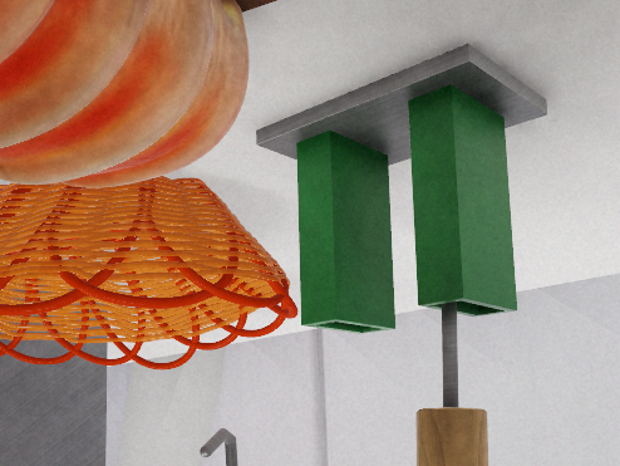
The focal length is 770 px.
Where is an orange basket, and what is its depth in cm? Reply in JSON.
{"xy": [50, 226], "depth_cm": 24.0}
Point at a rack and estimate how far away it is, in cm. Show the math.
Position in the image: (465, 250)
Edge pixels: (389, 75), (446, 302)
Size in pixels = sqrt((446 - 389)**2 + (302 - 75)**2) = 234 px
Real size ~ 6.3 cm
Depth = focal length * real size / size in pixels = 770 * 6.3 / 234 = 20.7 cm
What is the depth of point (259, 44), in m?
0.19
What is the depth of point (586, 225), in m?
0.36
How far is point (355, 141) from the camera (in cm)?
23.8
